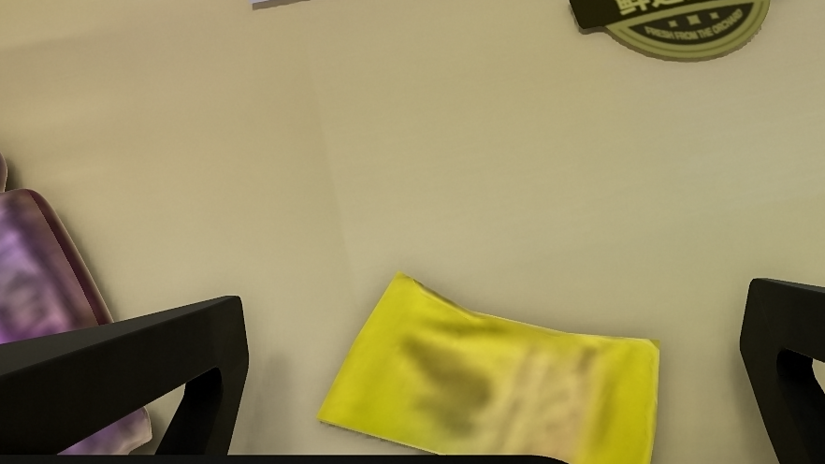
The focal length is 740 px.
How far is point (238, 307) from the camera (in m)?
0.127
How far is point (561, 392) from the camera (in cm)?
13.6
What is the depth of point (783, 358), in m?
0.117
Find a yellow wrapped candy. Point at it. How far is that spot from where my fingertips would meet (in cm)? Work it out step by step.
Where the fingertips would meet: pixel (494, 320), depth ≈ 13.1 cm
Yellow wrapped candy: pixel (501, 370), depth ≈ 13.8 cm
Forward = object depth - fingertip depth = 13.8 - 13.1 = 0.7 cm
Right of the fingertips ≈ 0.2 cm
Down from the fingertips ≈ 1.0 cm
Distance = √(forward² + right² + down²) = √(0.7² + 0.2² + 1.0²) = 1.2 cm
